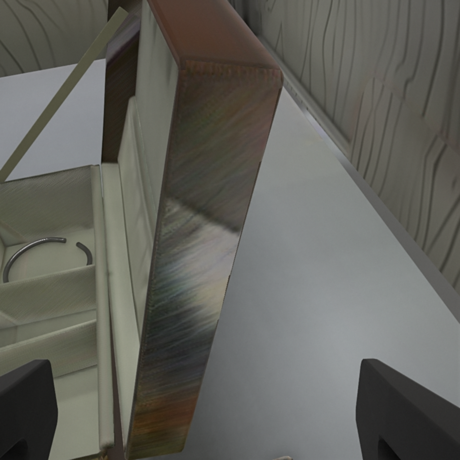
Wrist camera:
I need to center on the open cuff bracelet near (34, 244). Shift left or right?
Looks like left.
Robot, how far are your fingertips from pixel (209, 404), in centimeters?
My estimate: 21.6 cm.
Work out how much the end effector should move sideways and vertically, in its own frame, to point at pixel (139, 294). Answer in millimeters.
Go 42 mm left and 67 mm down.
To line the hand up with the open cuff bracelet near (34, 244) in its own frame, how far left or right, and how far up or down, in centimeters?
Move 14.8 cm left and 10.1 cm down.
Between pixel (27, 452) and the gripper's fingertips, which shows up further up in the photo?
The gripper's fingertips are further up in the photo.
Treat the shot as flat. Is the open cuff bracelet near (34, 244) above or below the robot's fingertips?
In the shot, the open cuff bracelet near (34, 244) is above the robot's fingertips.
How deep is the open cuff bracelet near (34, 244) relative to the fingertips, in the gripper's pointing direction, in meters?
0.294 m along the approach axis.
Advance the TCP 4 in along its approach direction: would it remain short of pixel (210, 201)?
No.
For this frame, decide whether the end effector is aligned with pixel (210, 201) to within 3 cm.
Yes.
